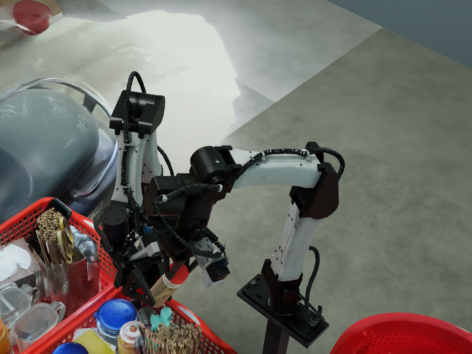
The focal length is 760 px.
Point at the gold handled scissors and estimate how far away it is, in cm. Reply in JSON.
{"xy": [71, 250], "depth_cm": 167.8}
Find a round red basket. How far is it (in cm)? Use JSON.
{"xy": [454, 337], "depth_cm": 184.6}
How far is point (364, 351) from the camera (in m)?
1.868
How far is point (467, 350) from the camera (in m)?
1.831
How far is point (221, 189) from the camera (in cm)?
130.7
